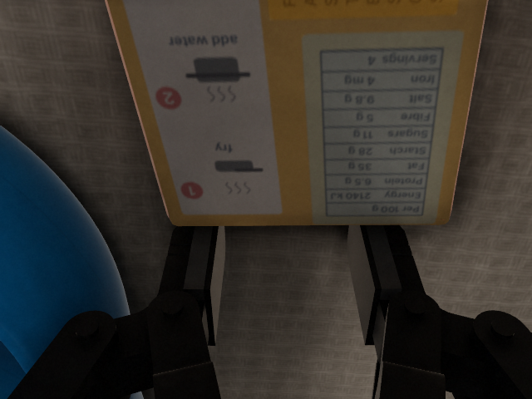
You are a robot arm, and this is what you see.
**Question:** How far does the hand have to reach forward to get level with point (x=432, y=241)? Answer in a sentence.
**Answer:** Point (x=432, y=241) is 1.0 cm ahead.

**Question:** Looking at the gripper, is point (x=249, y=366) off to its left or its right? Answer in a sentence.
**Answer:** I'm going with left.

**Question:** Compute the distance along the gripper's forward axis from the finger tips to point (x=55, y=112). Tell me briefly.
**Answer:** About 1.0 cm, forward only.

**Question:** In which lateral direction, left or right, does point (x=432, y=241) sit relative to the gripper? Tell me briefly.
**Answer:** Right, that's it.

